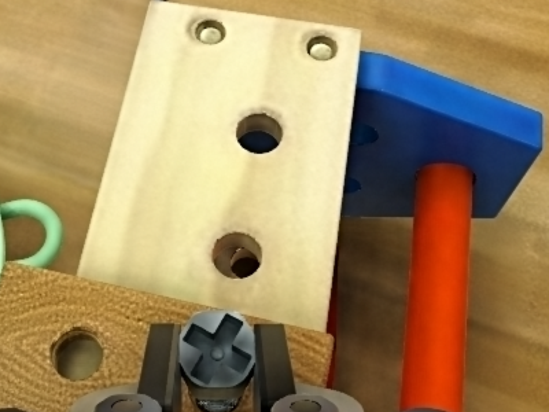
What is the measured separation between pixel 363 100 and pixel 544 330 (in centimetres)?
14.2

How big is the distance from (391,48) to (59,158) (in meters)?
0.169

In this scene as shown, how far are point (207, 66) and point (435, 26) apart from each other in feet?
0.648

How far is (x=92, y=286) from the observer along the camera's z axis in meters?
0.228

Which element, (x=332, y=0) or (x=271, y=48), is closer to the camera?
(x=271, y=48)

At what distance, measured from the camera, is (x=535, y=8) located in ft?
1.458

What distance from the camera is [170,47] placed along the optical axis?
0.901ft

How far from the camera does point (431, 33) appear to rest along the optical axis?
0.434 m

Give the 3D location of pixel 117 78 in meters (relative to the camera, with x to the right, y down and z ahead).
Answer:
(-0.075, -0.061, 0.412)

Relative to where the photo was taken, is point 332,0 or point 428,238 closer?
point 428,238

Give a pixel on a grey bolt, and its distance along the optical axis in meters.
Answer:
(228, 371), 0.184 meters

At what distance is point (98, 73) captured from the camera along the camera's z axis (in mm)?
413

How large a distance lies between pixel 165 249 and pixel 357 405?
9.6cm

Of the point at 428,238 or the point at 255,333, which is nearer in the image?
the point at 255,333

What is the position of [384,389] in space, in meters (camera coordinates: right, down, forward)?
(0.044, 0.073, 0.355)

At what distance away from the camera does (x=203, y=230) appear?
24.8cm

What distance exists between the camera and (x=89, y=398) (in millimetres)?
164

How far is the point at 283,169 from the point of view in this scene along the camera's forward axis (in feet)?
0.846
